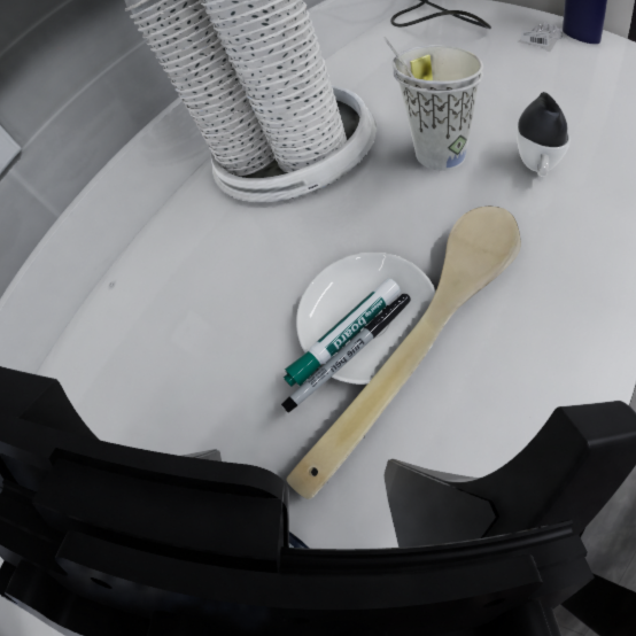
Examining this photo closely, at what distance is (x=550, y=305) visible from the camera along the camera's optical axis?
0.274 m

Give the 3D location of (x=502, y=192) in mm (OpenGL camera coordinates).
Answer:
(197, 133, -336)

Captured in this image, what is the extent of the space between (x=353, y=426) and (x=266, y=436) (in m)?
0.081

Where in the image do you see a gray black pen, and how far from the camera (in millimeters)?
[339, 361], 275 millimeters

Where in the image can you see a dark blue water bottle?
(592, 5)

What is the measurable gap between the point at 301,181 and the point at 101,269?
0.973 feet

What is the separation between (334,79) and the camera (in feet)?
1.671

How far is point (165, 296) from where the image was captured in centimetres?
39.0

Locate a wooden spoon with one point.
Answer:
(498, 235)

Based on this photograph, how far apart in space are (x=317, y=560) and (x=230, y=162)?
0.448m

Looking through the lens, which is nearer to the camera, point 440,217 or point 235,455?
point 235,455

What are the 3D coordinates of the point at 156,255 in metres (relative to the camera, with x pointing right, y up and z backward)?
(-0.206, 0.078, -0.425)

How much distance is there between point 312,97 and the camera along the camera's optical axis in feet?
1.035

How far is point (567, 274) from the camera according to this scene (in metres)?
0.280

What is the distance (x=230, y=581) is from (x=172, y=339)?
36.6 centimetres

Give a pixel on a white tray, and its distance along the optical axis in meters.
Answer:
[273,189], 0.392 meters

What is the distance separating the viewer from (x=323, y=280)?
0.325m

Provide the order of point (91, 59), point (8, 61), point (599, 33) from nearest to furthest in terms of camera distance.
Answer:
point (8, 61)
point (91, 59)
point (599, 33)

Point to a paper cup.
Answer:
(455, 94)

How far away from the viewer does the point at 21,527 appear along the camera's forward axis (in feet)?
0.097

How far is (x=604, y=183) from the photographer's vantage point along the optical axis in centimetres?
30.7

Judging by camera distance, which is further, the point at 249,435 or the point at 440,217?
the point at 440,217
